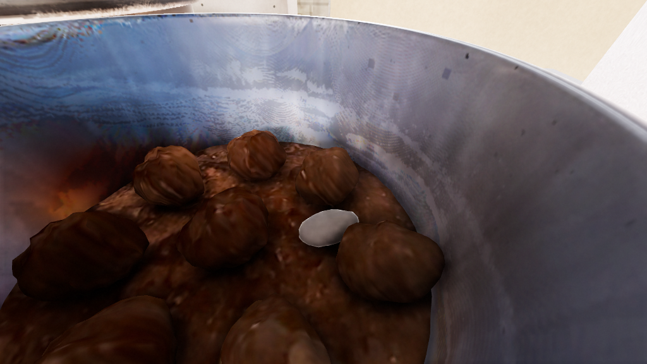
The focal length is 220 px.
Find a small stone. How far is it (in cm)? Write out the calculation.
Position in the image: (326, 230)
Opposite edges: (324, 211), (332, 244)
Apparent size = sqrt((332 - 324)^2 + (244 - 211)^2) = 34 px
Physical size: about 1.4 cm
Distance from the camera = focal length * physical size / apparent size = 220 * 1.4 / 34 = 9.1 cm
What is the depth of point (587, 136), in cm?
3.7
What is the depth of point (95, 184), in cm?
10.3
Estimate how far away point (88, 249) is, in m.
0.067
